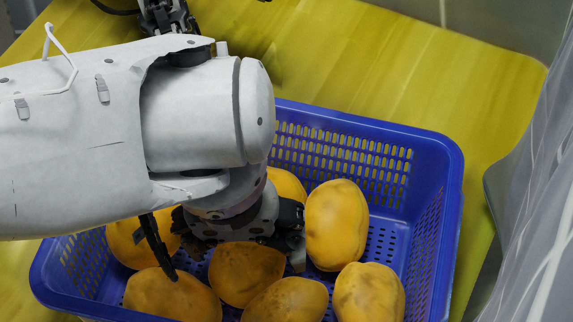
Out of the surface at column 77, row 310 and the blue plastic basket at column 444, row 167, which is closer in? surface at column 77, row 310
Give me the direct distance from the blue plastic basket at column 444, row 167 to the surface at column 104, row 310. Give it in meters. 0.338
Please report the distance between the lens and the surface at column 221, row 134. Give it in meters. 0.556
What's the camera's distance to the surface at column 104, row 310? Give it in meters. 0.694
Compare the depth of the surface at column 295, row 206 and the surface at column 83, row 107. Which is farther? surface at column 295, row 206
